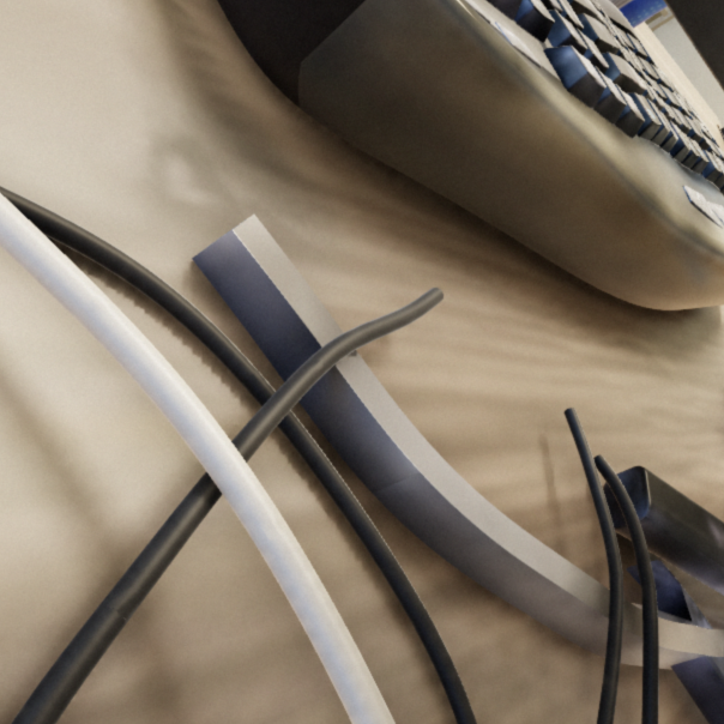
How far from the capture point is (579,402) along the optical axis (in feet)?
0.84

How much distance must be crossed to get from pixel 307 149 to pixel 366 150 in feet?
0.08

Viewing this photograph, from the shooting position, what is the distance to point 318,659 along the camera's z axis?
12.9cm

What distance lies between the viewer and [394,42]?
0.543ft

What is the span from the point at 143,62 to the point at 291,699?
0.12 meters

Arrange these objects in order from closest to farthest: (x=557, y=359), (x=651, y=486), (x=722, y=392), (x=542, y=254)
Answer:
(x=651, y=486) < (x=557, y=359) < (x=542, y=254) < (x=722, y=392)

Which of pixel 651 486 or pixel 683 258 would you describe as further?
pixel 683 258

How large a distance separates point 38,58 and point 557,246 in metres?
0.18

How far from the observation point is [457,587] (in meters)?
0.17

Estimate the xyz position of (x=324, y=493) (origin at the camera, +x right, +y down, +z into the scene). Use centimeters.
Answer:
(-0.7, 2.5, 14.5)

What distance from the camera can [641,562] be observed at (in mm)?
199

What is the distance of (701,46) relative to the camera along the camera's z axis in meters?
0.06

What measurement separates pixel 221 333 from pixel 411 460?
0.04 meters

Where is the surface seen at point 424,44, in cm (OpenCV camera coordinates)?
(1.5, -7.1, 16.6)

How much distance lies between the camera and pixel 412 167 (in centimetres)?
21.3

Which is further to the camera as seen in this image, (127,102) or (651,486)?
(651,486)

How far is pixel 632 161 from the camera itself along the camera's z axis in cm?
23.3
